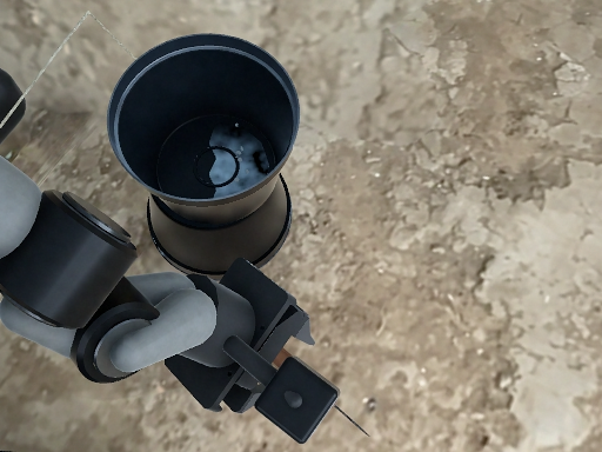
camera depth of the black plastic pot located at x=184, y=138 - 60cm
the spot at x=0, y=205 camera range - 34cm
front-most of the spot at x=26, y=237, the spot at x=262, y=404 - the spot at x=26, y=237
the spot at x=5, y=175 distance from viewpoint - 35cm
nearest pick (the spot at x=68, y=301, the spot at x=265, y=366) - the spot at x=68, y=301
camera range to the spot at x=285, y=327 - 49cm
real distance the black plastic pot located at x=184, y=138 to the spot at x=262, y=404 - 27cm
